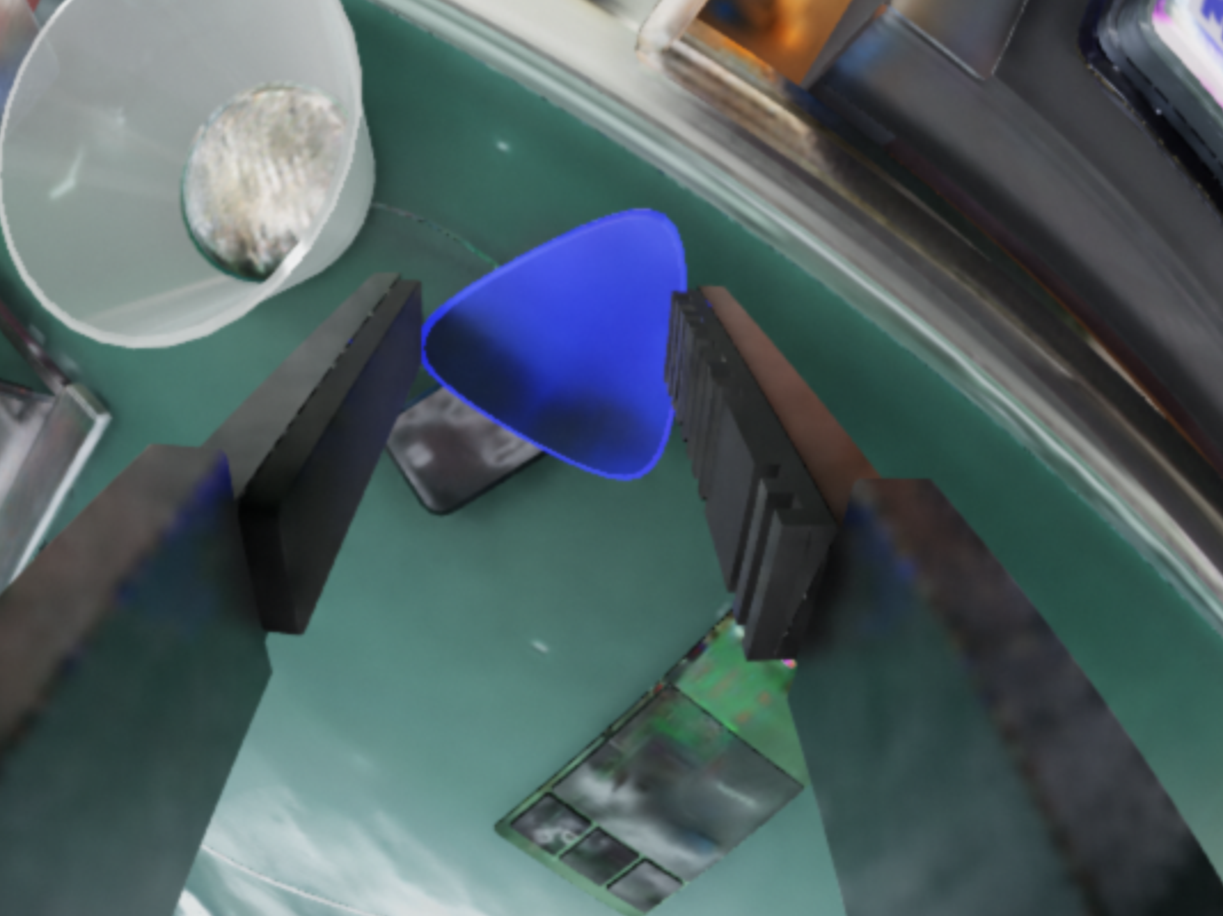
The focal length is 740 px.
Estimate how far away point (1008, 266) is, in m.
0.118
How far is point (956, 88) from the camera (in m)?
0.092
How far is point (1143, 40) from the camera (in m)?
0.073
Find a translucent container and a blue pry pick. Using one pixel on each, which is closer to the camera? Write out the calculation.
Translucent container: at (117, 145), depth ≈ 14.3 cm
Blue pry pick: at (592, 324), depth ≈ 9.4 cm
Comparison: 9.4 < 14.3
Closer: blue pry pick
